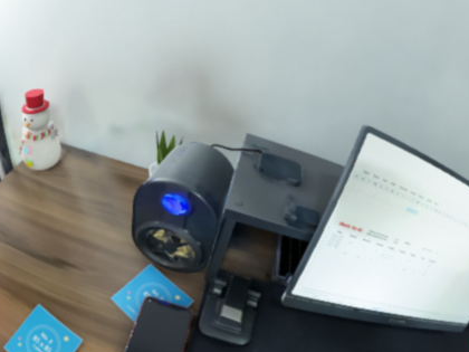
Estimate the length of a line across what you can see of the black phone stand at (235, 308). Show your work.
Real span ≈ 7.6 cm
Endpoints: (206, 300), (255, 314)
Apparent span = sqrt((255 - 206)^2 + (314 - 300)^2) = 51 px
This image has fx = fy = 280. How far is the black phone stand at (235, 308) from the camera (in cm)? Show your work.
Depth = focal length * real span / apparent span = 280 * 7.6 / 51 = 41.7 cm
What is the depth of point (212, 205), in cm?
33.7
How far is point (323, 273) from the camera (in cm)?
33.9
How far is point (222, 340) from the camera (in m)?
0.37
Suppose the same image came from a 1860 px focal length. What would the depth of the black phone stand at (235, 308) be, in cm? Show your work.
Depth = focal length * real span / apparent span = 1860 * 7.6 / 51 = 277.2 cm
